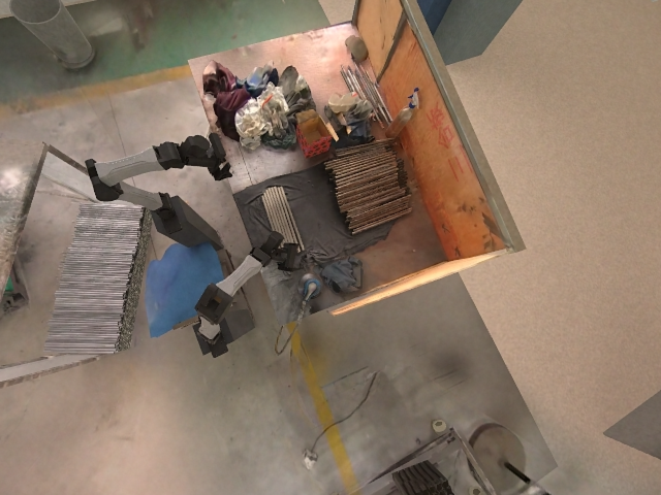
**Question:** distance from camera to the red patterned cardboard box seen at (312,123)? Use m.
**Answer:** 1.4

**Question:** Is the surface at (116,296) further back in the scene than the surface at (92,163)? Reply YES or NO.
**Answer:** YES.

**Question:** Less than 1 m between the lens and the surface at (74,347)? Reply YES or NO.
**Answer:** NO.

**Question:** Say the depth of the surface at (234,333). Use m.
**Answer:** 1.3

**Question:** What's the z-distance of the surface at (317,179) from the camera? Use m.
**Answer:** 1.4

**Question:** What depth would a depth sensor at the camera report for the surface at (409,484)? Use m.
**Answer:** 1.6

**Question:** Is distance camera to the surface at (100,294) smaller than 3 m? Reply YES or NO.
**Answer:** YES.

